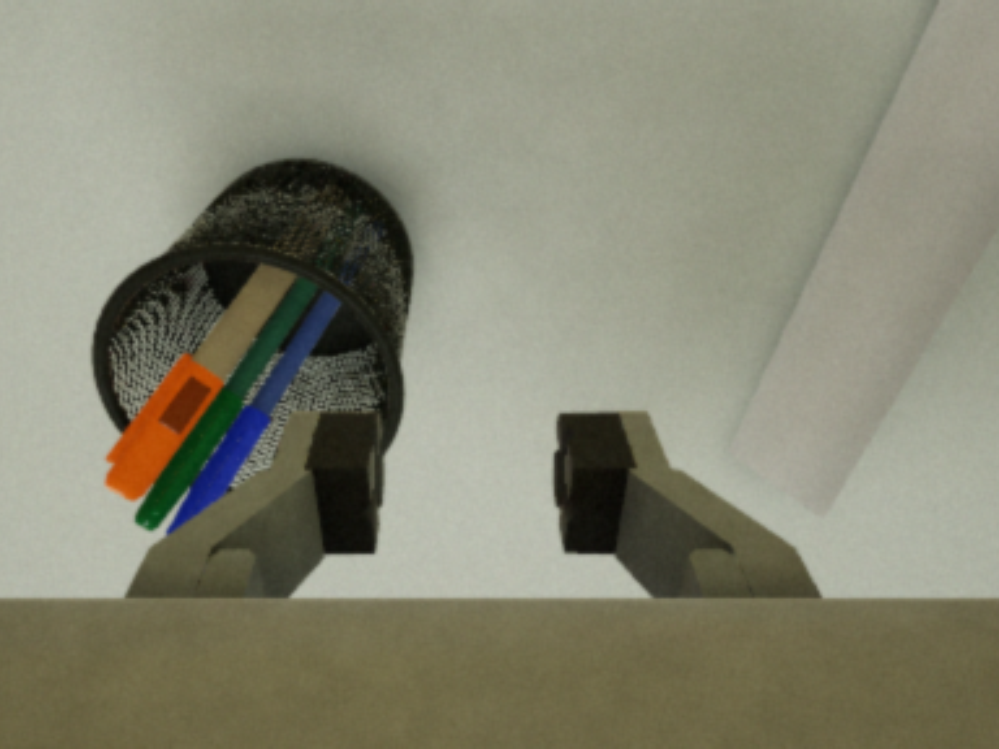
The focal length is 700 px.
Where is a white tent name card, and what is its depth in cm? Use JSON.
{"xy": [836, 365], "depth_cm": 28.7}
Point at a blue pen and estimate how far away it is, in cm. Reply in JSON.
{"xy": [230, 448], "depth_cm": 22.2}
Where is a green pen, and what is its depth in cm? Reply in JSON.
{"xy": [165, 500], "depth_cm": 20.6}
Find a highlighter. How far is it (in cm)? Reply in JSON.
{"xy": [209, 360], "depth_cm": 22.2}
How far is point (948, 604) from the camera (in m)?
0.072
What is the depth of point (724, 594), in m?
0.081
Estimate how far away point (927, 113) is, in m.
0.244
